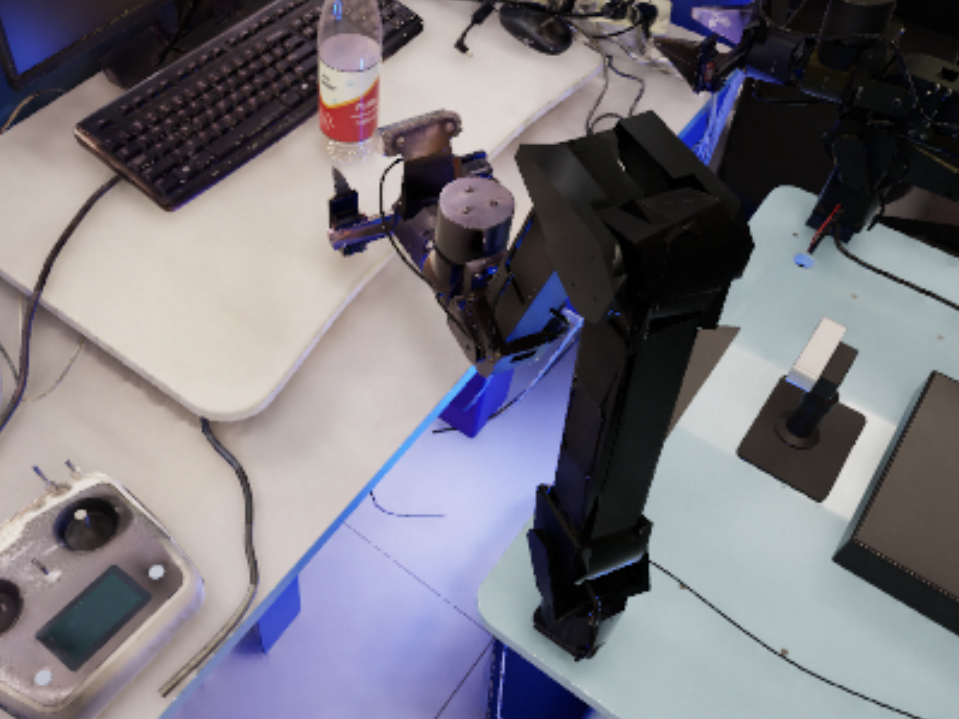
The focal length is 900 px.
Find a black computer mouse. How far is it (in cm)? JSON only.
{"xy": [532, 30], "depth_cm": 111.4}
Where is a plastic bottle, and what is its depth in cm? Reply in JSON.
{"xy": [356, 123], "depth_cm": 94.3}
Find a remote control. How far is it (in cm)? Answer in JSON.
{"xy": [68, 650], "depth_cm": 66.4}
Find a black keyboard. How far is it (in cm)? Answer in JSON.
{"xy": [147, 133], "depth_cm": 97.0}
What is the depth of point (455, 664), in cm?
144.7
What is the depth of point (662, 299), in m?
0.461
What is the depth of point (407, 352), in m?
0.912
